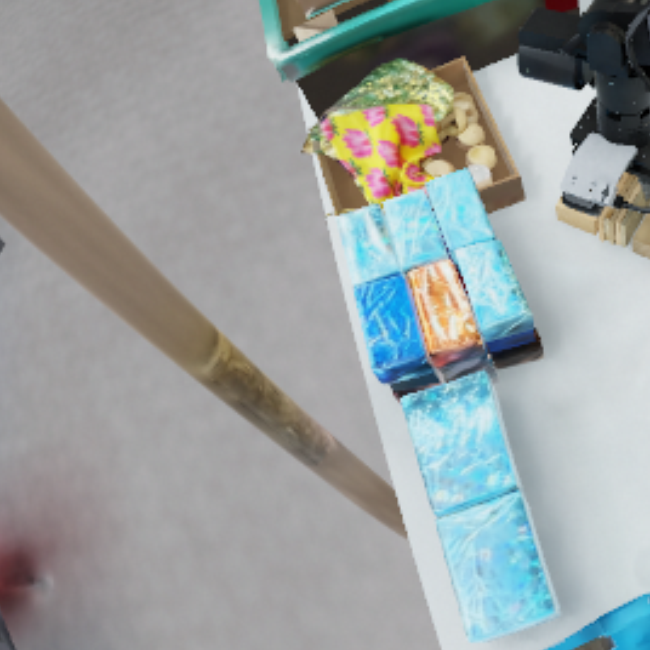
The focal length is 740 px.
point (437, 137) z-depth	89.4cm.
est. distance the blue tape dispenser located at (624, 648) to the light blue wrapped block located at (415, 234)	45.8cm.
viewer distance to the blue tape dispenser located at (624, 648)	56.2cm.
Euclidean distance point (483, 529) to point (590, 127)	41.3cm.
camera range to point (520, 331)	70.7cm.
